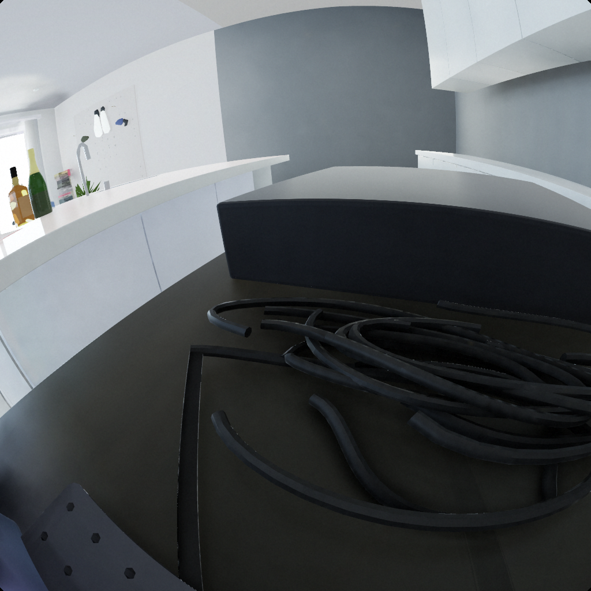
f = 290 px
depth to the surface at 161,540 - 9cm
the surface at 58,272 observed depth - 40cm
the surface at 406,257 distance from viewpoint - 23cm
